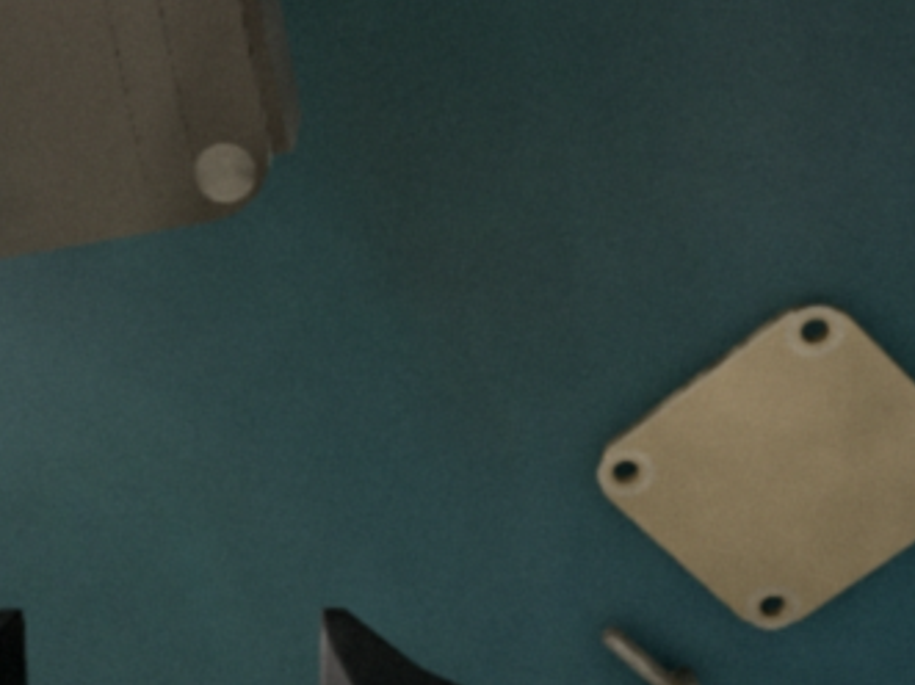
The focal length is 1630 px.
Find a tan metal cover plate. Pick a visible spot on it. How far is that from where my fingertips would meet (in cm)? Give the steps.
Where the fingertips would meet: pixel (173, 662), depth ≈ 18.4 cm
Tan metal cover plate: pixel (778, 506), depth ≈ 38.3 cm
Ahead = object depth - fingertip depth = 38.3 - 18.4 = 19.9 cm
Right of the fingertips ≈ 13.1 cm
Down from the fingertips ≈ 2.6 cm
Straight-line distance = sqrt(ahead^2 + right^2 + down^2) = sqrt(19.9^2 + 13.1^2 + 2.6^2) = 24.0 cm
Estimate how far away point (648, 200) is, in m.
0.355
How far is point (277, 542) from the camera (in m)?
0.397
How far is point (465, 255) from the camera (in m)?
0.362
